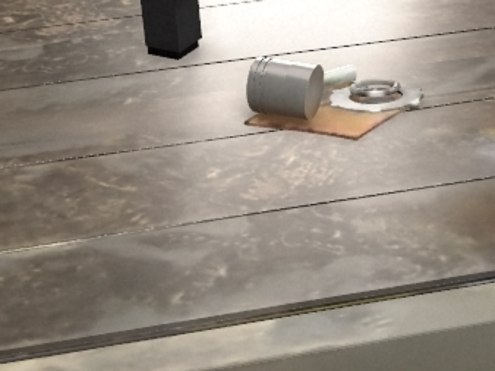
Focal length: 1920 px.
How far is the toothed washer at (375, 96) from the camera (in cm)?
225.4
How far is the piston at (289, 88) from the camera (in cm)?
225.3
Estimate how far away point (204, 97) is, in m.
2.285
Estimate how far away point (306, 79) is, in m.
2.168
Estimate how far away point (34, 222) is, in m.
2.024
